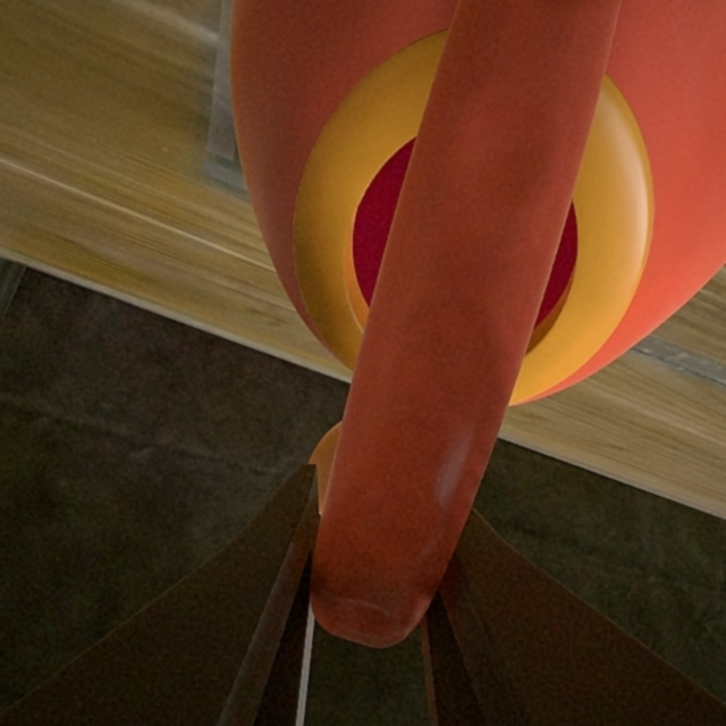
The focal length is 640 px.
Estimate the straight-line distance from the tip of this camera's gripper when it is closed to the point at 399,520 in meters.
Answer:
0.05

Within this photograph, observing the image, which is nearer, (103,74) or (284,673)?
(284,673)

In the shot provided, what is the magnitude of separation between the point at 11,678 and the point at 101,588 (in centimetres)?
8.9

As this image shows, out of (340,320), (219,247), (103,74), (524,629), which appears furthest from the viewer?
(219,247)

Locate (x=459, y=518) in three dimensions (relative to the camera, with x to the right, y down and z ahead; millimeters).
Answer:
(10, 16, 64)

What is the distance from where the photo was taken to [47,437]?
1.795ft

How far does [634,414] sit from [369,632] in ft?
1.45

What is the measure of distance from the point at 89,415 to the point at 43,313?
0.10m

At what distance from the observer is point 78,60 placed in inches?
10.90

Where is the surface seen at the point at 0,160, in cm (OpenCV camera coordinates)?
(-21.5, -12.0, 37.8)

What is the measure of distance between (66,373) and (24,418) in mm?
50

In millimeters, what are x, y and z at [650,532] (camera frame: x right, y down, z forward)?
(297, 175, 657)

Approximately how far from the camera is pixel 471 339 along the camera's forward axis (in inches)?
2.19

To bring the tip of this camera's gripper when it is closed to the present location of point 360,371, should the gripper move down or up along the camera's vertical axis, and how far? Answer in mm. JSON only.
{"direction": "up", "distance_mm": 22}

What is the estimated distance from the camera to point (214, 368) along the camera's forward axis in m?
0.59

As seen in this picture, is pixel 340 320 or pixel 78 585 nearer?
pixel 340 320

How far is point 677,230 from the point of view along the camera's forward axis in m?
0.09

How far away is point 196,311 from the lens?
1.718 ft

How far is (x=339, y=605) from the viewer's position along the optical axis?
0.08 metres

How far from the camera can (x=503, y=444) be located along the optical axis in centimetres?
63.8

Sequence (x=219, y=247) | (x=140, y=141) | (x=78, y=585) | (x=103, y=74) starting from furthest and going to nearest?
(x=78, y=585) > (x=219, y=247) > (x=140, y=141) > (x=103, y=74)

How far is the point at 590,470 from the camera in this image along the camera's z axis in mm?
637

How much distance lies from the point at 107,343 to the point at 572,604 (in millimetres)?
573

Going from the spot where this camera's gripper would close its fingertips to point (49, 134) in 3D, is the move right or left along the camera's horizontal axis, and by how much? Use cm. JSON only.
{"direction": "left", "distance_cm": 16.7}

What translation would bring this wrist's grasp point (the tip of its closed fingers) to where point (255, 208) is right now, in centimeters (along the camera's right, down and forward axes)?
(-2.2, -5.3, 1.0)

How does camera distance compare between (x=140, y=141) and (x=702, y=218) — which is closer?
(x=702, y=218)

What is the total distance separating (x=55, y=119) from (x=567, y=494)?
21.50 inches
